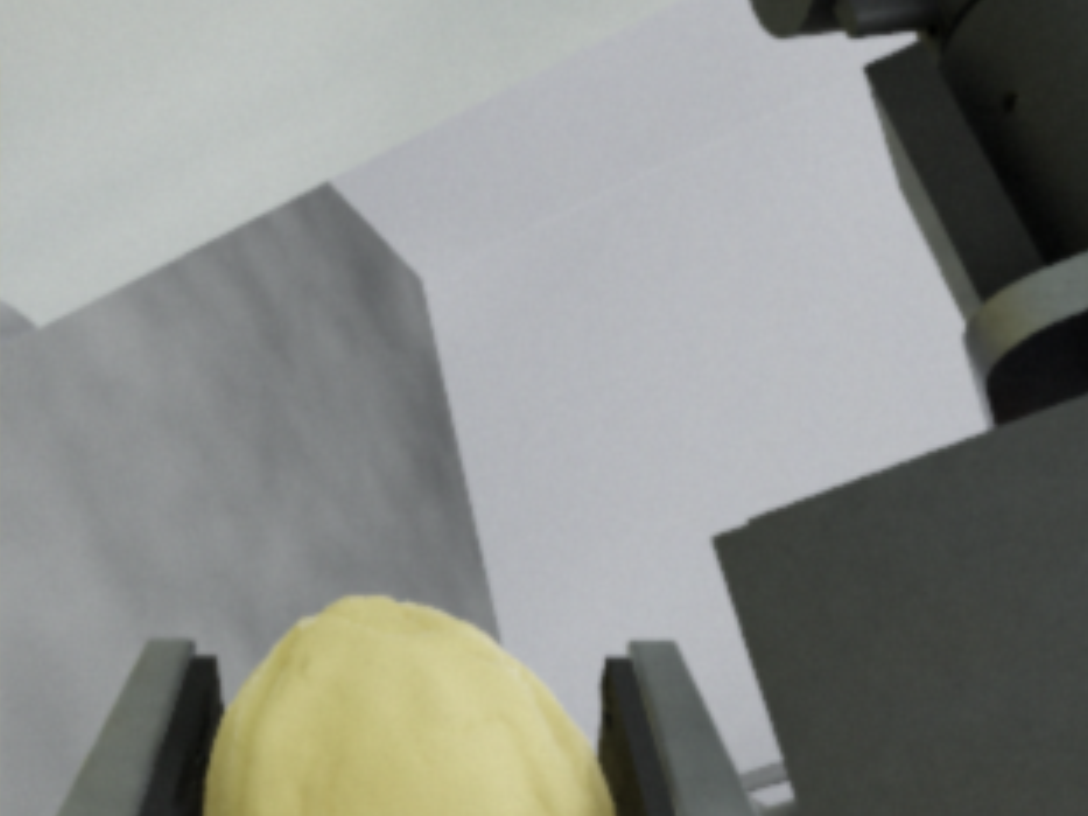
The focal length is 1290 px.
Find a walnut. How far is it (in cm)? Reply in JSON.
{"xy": [379, 716], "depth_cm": 8.7}
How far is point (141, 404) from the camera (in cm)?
201.6
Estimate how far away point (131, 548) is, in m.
1.84
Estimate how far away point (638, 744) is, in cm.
9.5
